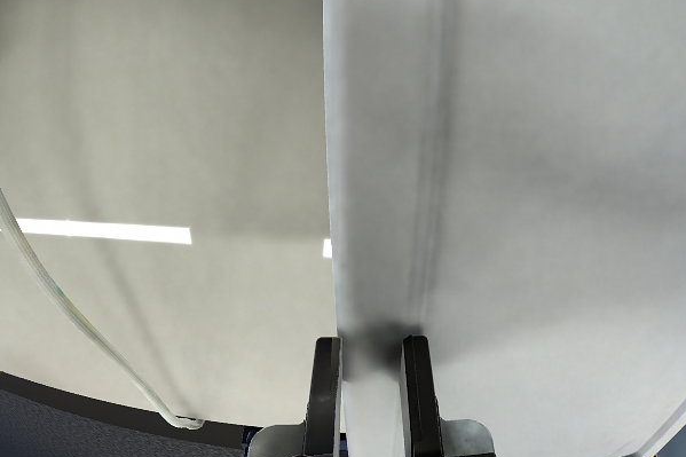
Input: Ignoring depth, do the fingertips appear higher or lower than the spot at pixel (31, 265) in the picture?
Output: The fingertips are lower in the picture.
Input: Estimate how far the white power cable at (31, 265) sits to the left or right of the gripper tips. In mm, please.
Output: It comes to 190 mm left.
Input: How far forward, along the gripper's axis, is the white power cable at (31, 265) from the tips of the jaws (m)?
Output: Close to 0.052 m.
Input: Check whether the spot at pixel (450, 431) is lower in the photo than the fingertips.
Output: Yes.
